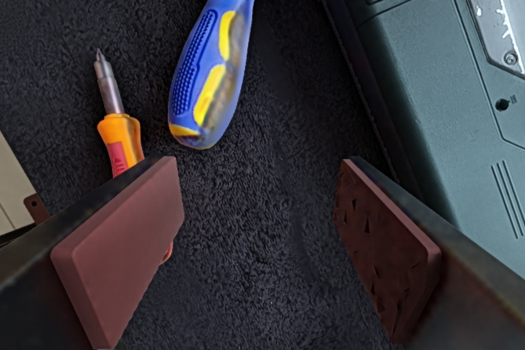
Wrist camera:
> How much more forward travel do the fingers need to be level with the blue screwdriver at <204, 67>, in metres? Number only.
0.049
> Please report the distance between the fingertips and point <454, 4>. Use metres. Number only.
0.122
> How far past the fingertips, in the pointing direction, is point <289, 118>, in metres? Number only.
0.075
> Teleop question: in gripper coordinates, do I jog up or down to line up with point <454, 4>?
up
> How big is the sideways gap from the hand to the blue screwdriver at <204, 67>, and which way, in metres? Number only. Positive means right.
-0.023
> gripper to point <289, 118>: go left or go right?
right
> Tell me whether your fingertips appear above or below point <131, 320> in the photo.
above
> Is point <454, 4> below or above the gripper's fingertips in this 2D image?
above
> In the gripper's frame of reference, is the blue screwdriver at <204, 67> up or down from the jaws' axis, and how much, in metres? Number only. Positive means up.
0.035
